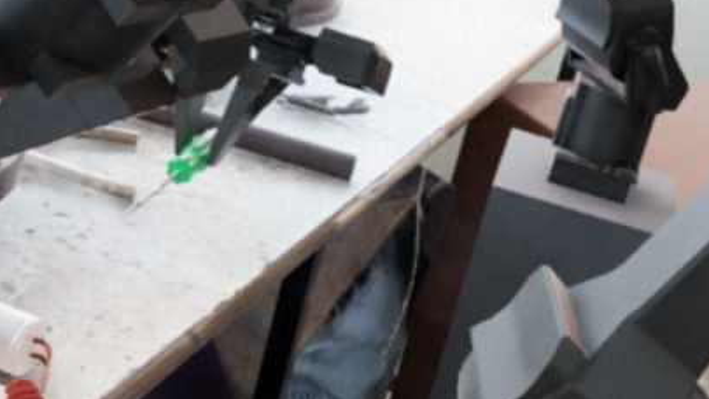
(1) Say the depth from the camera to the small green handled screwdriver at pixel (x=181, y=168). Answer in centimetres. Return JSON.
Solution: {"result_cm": 93}
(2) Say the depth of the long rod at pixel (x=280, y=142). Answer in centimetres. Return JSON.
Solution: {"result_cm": 105}
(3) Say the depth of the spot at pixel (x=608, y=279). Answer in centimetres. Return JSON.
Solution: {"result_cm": 56}
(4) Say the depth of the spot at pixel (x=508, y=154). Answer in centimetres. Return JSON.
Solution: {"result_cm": 120}
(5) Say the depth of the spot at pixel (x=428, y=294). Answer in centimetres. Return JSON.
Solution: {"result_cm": 152}
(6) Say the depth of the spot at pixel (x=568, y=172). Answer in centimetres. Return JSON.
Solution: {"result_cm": 116}
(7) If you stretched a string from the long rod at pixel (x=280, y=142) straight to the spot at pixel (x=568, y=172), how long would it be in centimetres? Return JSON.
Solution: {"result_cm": 24}
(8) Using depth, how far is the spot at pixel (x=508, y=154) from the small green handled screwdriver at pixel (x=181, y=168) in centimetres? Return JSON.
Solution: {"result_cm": 35}
